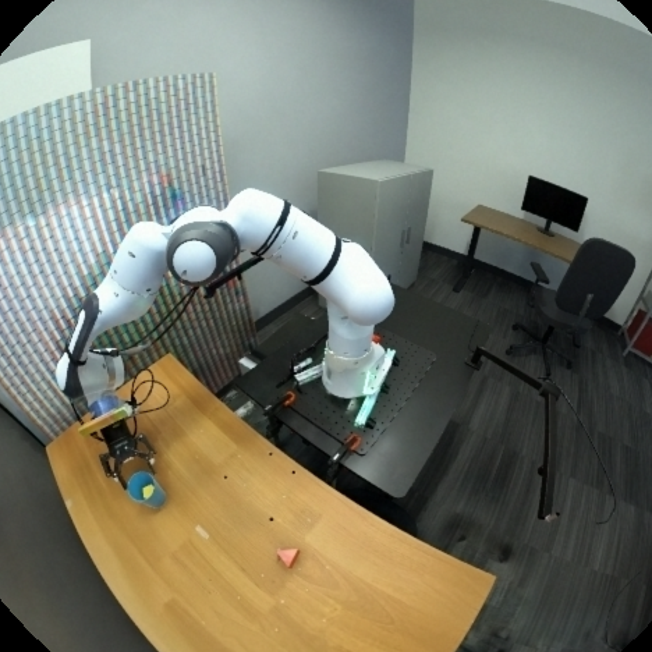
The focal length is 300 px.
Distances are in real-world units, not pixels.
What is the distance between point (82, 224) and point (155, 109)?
0.479m

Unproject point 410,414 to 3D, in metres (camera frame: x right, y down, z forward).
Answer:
(0.239, 0.253, 0.799)

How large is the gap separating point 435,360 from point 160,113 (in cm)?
133.1

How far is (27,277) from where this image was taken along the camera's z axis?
1.987 ft

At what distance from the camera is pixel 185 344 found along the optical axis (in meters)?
1.277

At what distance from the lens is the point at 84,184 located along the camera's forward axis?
2.200 feet

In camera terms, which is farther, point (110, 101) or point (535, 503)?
point (535, 503)

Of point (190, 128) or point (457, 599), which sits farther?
point (190, 128)

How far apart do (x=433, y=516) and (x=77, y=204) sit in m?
1.915

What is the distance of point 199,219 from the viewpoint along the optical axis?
425 mm

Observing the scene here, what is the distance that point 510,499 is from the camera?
45.25 inches

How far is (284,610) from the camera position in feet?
1.322

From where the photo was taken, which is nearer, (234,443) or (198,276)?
(198,276)

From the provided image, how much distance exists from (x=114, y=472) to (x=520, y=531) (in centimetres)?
168.0

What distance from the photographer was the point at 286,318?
2320 mm

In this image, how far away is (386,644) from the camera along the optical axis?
13.23 inches

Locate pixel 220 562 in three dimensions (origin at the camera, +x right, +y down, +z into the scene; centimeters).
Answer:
(-23.5, 51.5, 47.9)

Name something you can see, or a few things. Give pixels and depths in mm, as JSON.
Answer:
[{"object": "blue cup", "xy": [134, 485], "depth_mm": 541}]
